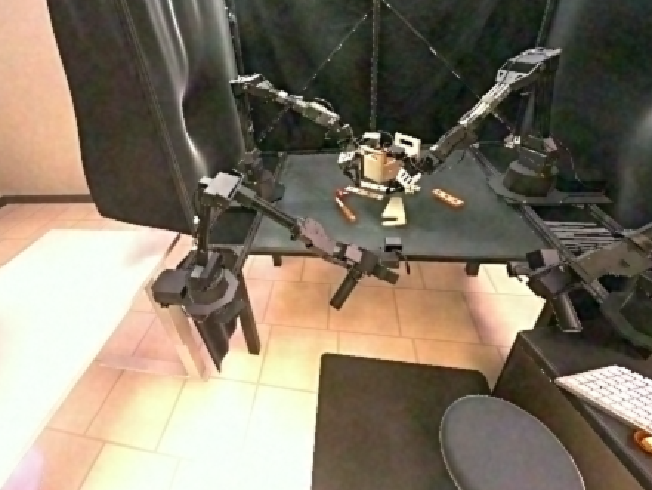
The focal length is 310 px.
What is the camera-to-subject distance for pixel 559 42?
3.778 feet

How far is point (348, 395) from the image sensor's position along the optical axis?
1433 mm

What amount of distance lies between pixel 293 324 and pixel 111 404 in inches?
35.92

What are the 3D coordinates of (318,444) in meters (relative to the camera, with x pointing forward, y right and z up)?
(1.294, -0.060, -0.729)

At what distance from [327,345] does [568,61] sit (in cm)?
144.5

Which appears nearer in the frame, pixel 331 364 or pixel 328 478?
pixel 328 478

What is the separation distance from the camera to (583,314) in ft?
4.175

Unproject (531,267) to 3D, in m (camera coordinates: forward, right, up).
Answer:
(0.709, 0.386, -0.030)

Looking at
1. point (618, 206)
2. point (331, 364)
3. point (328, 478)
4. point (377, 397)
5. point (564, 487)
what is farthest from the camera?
point (331, 364)

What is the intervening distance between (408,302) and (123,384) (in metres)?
1.486

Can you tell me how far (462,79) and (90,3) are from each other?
1.348 metres

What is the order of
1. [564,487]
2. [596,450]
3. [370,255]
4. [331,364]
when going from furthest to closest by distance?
[331,364], [596,450], [564,487], [370,255]

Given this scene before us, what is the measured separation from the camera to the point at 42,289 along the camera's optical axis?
2.923 ft

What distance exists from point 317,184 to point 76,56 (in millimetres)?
933

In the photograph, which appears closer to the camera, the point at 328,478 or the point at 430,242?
the point at 430,242

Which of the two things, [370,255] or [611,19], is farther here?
[611,19]

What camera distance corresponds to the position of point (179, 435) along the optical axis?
1.278 metres

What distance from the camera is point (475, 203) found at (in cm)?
114.6

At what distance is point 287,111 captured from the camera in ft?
4.656

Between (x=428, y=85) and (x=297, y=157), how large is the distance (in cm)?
65.4

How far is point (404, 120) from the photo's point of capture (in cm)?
144.5

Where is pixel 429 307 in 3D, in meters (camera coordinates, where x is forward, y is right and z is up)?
(1.790, 0.492, -0.291)

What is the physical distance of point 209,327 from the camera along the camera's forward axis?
47.47 inches
